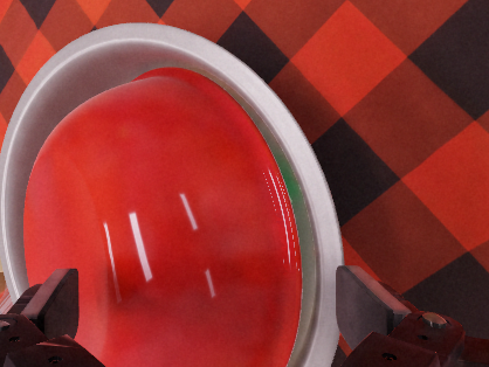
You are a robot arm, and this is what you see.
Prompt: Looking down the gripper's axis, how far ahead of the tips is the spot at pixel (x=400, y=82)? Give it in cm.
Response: ~5.3 cm.

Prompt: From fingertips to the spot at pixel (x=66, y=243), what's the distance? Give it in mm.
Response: ~59 mm.

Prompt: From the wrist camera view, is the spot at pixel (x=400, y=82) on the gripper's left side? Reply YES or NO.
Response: NO.

